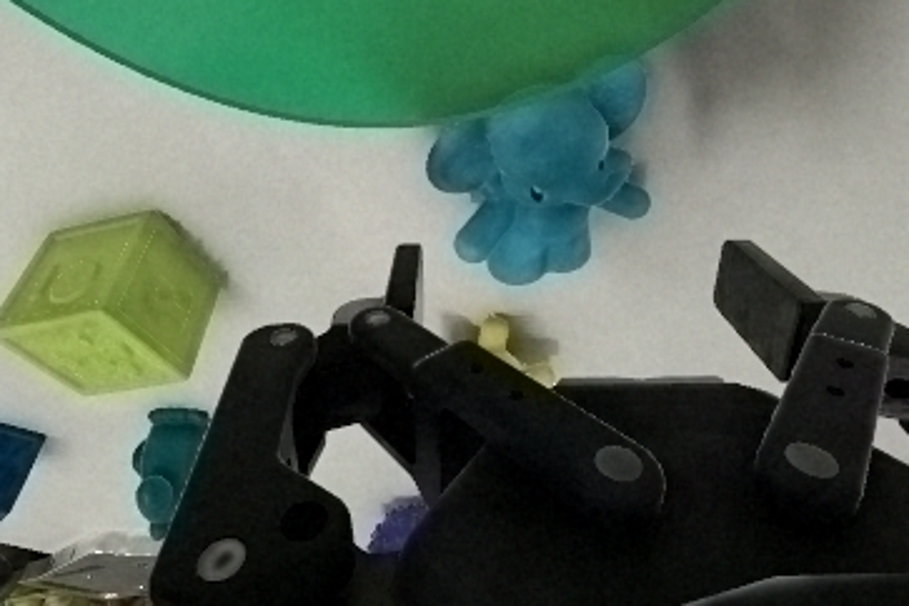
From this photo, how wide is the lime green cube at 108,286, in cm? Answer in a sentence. The lime green cube at 108,286 is approximately 8.1 cm in width.
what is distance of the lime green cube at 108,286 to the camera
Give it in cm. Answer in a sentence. Relative to the camera, the lime green cube at 108,286 sits at a depth of 21.1 cm.
